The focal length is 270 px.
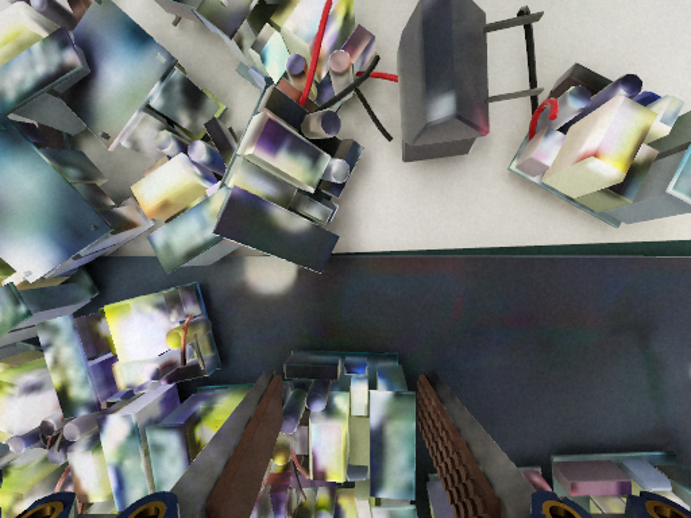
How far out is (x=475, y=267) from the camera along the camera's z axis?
0.125 m

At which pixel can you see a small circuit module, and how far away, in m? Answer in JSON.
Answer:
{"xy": [590, 153], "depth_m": 0.090}

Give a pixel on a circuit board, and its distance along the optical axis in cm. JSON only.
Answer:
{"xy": [127, 116], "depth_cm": 10.7}

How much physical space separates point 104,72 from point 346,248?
12.5 cm

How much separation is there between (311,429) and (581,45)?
0.202 meters

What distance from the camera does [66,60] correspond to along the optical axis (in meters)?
0.106

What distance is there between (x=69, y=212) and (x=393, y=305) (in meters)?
0.144

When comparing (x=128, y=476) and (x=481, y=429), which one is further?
(x=128, y=476)

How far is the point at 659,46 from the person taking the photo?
0.380 ft

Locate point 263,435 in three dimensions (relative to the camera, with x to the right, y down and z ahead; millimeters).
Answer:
(-25, 54, 82)

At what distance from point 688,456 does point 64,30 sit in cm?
32.2

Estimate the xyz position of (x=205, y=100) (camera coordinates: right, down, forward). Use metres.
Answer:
(-0.064, -0.072, 0.122)

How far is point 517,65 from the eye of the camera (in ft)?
0.399

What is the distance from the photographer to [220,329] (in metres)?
0.139

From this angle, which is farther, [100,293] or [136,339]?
[100,293]

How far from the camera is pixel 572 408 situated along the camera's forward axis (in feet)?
0.412

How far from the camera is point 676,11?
0.114 metres

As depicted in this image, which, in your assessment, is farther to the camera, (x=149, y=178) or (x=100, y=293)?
(x=100, y=293)

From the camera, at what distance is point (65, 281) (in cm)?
14.0
